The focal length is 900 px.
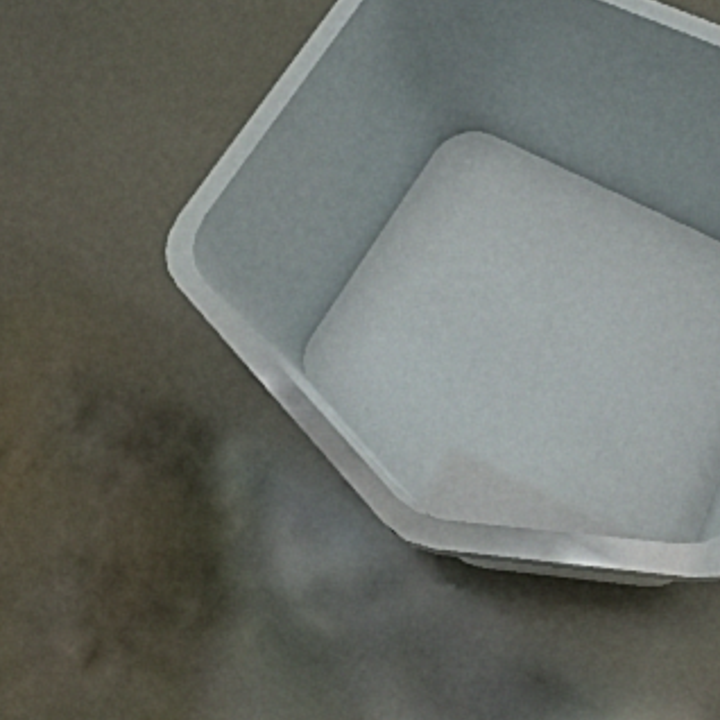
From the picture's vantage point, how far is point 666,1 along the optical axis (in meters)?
0.283

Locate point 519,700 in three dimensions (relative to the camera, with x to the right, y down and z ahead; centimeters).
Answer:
(3.9, 8.2, 21.6)

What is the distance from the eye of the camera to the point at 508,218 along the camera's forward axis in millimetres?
262

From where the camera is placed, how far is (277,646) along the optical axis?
0.235 m

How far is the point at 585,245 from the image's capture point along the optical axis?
0.830 feet

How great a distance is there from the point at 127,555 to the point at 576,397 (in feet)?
0.426

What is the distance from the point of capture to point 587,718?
21.1cm

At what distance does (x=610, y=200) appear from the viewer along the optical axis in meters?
0.257

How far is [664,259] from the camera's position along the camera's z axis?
0.246 meters

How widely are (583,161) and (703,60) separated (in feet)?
0.201

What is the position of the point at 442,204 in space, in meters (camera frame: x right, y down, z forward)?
(0.025, -0.046, 0.269)

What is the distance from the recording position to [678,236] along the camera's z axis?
248mm

